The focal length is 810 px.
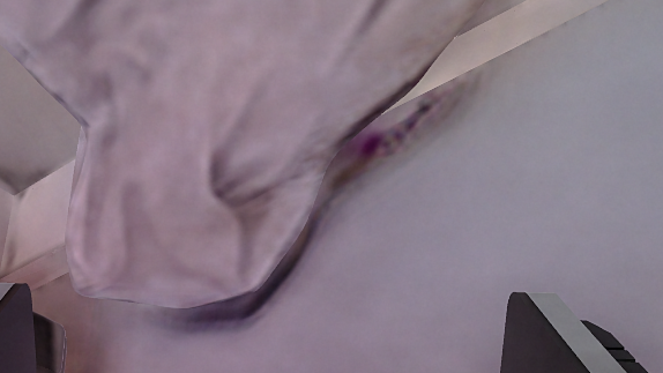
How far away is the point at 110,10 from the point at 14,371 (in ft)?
0.312

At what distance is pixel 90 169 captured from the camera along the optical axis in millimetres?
216

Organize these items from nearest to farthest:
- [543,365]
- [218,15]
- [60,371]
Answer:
[543,365]
[218,15]
[60,371]

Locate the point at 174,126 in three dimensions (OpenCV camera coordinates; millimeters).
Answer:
(-38, -14, 194)

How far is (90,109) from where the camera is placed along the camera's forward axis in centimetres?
20.8

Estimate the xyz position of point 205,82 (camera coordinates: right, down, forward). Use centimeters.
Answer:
(-2.9, -2.4, 18.8)

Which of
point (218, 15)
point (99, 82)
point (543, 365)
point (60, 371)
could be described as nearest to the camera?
point (543, 365)

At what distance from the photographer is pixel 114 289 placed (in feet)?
0.740

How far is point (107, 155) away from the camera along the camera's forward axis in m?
0.210

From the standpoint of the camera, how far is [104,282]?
223 mm

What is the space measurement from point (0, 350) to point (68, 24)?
0.334 feet

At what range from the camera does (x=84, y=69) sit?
204 mm

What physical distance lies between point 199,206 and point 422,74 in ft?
0.218

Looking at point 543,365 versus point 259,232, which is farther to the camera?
point 259,232

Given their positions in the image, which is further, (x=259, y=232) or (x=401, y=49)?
(x=259, y=232)

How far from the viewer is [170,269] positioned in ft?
0.722

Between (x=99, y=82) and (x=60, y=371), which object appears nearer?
(x=99, y=82)

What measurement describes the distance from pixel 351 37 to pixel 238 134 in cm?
3.6

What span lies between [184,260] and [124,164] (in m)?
0.032

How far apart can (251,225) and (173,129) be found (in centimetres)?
3.9

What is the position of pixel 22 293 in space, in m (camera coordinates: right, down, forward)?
(-0.054, 0.019, 0.136)

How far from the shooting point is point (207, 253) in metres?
0.219

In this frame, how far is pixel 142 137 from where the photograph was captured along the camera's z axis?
20.0cm
